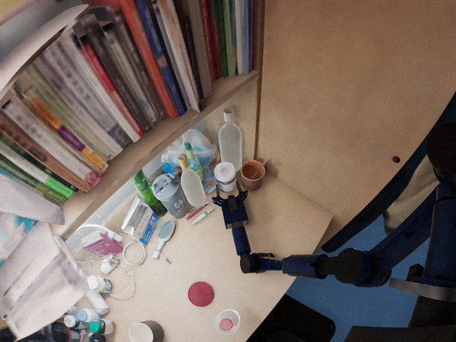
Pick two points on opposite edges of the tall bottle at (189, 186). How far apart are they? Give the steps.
Actual size ≈ 6.8 cm
Edge pixels: (183, 189), (201, 183)
Size in pixels = sqrt((201 - 183)^2 + (189 - 183)^2) = 19 px
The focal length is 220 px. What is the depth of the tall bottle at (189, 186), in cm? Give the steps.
Distance = focal length * actual size / size in pixels = 220 * 6.8 / 19 = 78.7 cm
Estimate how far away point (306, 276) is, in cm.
45.0
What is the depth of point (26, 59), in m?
0.15
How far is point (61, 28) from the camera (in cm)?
17.6
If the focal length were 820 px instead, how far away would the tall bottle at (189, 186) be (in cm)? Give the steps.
Distance = focal length * actual size / size in pixels = 820 * 6.8 / 19 = 293.5 cm
